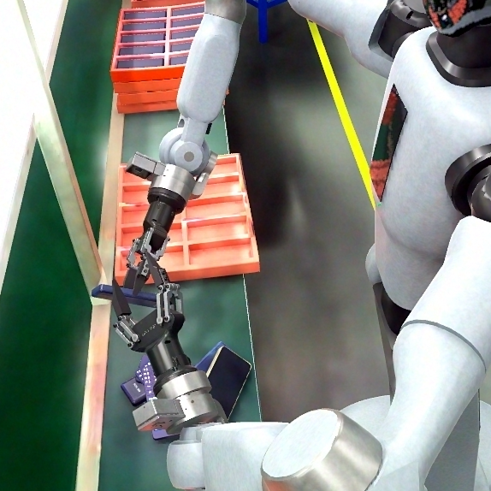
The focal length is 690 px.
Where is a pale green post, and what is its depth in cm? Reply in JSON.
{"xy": [54, 149], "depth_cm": 117.5}
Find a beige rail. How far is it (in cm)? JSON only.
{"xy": [91, 461], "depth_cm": 118.1}
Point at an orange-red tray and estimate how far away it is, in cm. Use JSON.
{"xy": [164, 84], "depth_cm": 190.9}
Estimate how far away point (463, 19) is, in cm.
76.2
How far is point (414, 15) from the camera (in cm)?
100.0
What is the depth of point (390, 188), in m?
0.920
